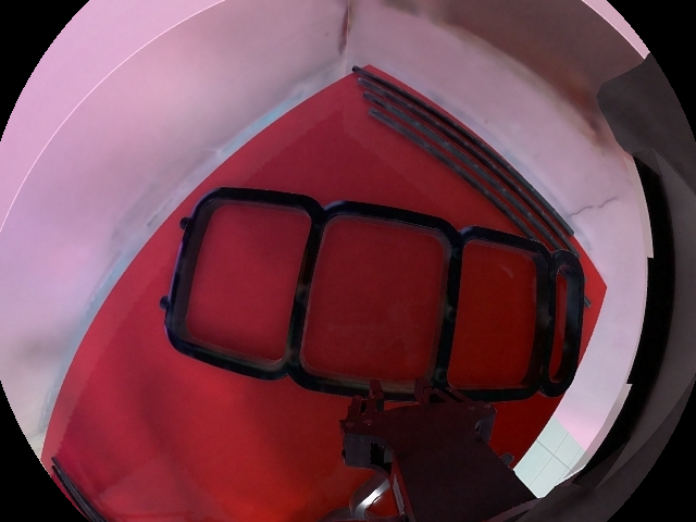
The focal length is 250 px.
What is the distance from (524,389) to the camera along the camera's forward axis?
20.5cm

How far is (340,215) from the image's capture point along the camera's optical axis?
24.4 centimetres

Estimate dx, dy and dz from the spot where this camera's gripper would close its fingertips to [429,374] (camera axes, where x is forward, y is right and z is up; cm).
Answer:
(4.2, 3.9, -0.9)

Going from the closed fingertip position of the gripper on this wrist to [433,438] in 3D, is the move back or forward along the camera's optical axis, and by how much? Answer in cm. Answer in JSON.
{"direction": "back", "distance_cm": 8.4}

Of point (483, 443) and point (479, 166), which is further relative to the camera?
point (479, 166)

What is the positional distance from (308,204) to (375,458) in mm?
215

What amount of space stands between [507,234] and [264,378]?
0.29 m

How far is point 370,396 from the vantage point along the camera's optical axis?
0.504 feet

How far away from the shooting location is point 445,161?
0.29 meters

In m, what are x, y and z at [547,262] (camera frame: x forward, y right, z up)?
(0.236, 0.236, -0.002)

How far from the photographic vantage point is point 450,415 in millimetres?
112

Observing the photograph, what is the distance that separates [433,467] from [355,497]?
21.0cm

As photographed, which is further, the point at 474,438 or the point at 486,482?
the point at 474,438

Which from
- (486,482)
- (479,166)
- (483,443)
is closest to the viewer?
(486,482)

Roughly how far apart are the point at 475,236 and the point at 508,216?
9.0 centimetres

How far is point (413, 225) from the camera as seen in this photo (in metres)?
0.24

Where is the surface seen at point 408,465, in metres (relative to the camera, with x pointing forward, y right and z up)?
(0.076, 0.024, -0.082)

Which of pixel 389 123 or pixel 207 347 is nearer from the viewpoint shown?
pixel 207 347

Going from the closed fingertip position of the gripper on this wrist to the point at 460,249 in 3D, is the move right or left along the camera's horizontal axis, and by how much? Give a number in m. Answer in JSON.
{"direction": "right", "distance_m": 0.073}

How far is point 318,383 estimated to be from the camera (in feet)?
0.68

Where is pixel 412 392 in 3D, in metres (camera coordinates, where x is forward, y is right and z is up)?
(0.206, 0.059, -0.120)

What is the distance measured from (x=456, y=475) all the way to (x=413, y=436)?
1.33 inches

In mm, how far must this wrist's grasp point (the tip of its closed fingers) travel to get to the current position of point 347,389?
50

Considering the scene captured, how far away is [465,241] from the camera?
237mm

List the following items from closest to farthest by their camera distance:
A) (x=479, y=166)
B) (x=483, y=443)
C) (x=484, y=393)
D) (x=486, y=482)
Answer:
(x=486, y=482) < (x=483, y=443) < (x=484, y=393) < (x=479, y=166)

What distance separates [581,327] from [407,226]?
27.0cm

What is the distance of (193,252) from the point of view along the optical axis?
0.777 feet
